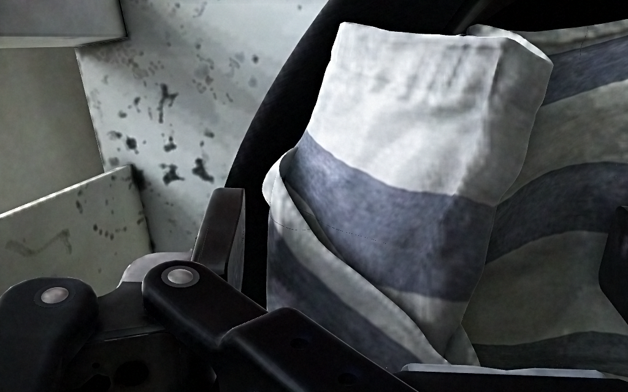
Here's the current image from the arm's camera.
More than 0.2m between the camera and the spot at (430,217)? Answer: nope
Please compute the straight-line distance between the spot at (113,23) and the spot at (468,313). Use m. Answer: ~0.202m
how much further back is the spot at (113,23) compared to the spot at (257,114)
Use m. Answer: ~0.130m
